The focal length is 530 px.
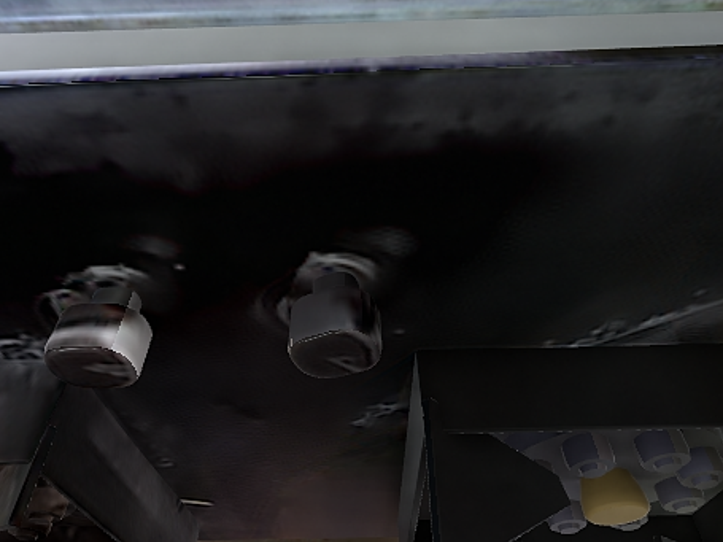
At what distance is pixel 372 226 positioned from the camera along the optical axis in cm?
19.5

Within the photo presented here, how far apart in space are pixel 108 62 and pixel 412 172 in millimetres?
119

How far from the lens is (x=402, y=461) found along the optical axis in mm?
342

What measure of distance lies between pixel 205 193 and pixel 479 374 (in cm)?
14.5

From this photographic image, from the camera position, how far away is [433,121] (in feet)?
0.54

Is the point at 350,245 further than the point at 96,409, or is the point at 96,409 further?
the point at 96,409

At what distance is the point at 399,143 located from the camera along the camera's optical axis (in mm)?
170

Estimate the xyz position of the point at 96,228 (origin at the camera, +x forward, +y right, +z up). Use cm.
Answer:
(19.2, -9.8, 1.6)

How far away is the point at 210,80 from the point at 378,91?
0.05 m

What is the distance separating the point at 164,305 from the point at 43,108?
0.307ft

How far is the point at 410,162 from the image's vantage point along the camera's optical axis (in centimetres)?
17.5

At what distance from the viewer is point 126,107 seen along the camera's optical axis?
0.16 m

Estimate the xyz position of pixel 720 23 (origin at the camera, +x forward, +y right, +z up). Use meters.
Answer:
(0.206, 0.138, 0.095)

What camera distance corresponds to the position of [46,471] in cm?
23.1

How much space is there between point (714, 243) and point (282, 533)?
1.270ft

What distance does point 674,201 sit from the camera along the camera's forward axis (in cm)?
19.0

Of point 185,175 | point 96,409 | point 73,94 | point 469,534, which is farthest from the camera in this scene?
point 96,409

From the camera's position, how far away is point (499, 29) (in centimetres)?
20.6

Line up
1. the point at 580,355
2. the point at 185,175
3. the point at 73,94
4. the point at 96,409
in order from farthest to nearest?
the point at 96,409, the point at 580,355, the point at 185,175, the point at 73,94

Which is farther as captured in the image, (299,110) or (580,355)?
(580,355)

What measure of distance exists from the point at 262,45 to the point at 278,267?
0.279ft

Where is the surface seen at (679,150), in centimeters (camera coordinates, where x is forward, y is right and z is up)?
(17.5, 10.4, 3.9)

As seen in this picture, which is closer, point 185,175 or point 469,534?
point 185,175
